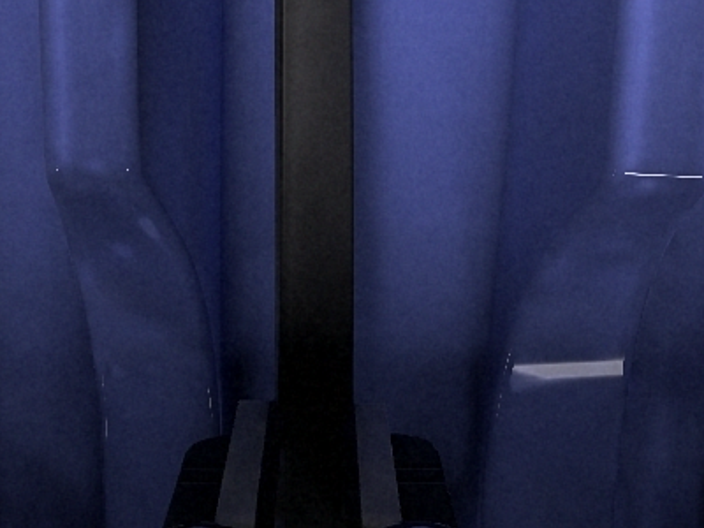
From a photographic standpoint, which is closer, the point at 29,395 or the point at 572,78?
the point at 572,78

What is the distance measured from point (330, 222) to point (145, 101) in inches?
1.29

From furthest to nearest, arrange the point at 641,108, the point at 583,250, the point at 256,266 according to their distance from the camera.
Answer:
1. the point at 256,266
2. the point at 583,250
3. the point at 641,108

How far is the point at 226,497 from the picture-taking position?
114 mm

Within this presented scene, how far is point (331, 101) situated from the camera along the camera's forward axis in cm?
13.0

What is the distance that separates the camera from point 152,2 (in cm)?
11.4

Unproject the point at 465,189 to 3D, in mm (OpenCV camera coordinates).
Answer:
(19, -13, 159)

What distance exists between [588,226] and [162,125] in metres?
0.06

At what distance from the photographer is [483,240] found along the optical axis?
0.530ft

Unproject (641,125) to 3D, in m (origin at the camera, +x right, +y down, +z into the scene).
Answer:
(0.035, -0.017, 0.113)

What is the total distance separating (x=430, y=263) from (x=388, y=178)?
17 millimetres

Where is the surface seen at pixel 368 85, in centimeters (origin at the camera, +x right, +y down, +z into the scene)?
(0.3, -3.0, 15.4)

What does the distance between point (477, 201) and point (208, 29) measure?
5.4 cm

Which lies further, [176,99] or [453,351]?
[453,351]

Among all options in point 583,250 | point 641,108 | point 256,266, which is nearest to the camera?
point 641,108

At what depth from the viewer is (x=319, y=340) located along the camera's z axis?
13.7cm

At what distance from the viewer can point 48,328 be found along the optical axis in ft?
0.54

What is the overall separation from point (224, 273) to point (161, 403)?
2.5 cm

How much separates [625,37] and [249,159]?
2.72 inches

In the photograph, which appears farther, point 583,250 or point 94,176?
point 583,250

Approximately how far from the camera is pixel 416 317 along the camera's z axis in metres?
0.17

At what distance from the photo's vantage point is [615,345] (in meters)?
0.16

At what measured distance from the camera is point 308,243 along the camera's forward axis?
0.13 metres
